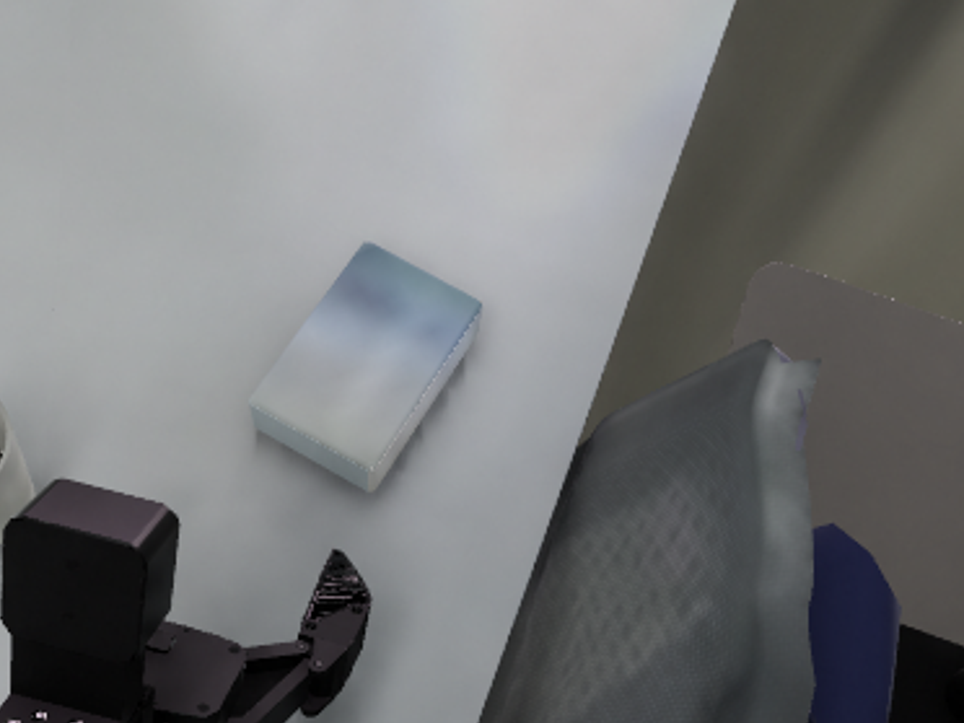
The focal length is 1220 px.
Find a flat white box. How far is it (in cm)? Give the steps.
Location: (327, 390)
Endpoints: (304, 455), (424, 272)
Size in the image = √((424 - 304)² + (455 - 272)²) = 219 px
Actual size ≈ 12.6 cm
Depth = focal length × actual size / size in the image = 1220 × 12.6 / 219 = 70.2 cm
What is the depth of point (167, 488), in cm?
66.6
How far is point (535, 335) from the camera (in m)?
0.728
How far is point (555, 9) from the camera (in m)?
0.834
